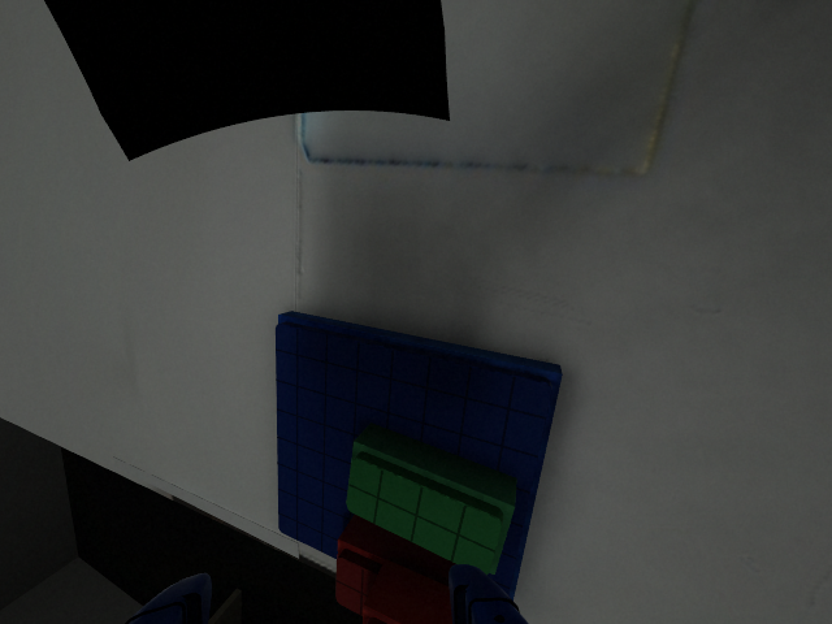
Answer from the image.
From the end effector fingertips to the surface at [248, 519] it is 0.195 m.
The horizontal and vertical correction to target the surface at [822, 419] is 0.132 m right and 0.022 m up.
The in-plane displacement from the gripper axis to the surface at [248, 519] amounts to 0.104 m left and 0.083 m down.
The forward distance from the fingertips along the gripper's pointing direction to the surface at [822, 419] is 0.032 m.
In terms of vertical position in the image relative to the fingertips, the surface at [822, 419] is further up.
